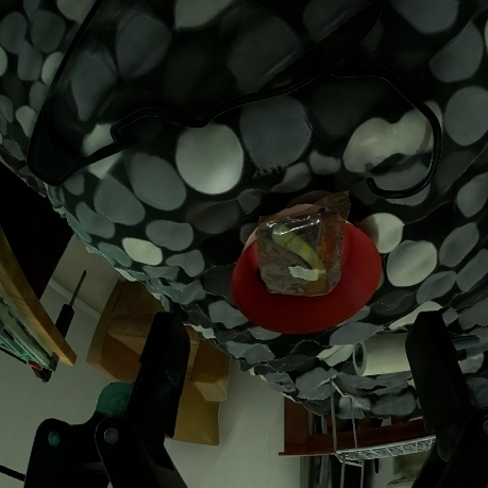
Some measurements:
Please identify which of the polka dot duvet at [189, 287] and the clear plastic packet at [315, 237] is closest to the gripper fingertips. The clear plastic packet
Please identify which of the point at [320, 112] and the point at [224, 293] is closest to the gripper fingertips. The point at [320, 112]
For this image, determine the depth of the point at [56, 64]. 120 mm
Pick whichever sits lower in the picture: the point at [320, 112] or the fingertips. The fingertips
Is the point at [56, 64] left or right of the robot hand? Left
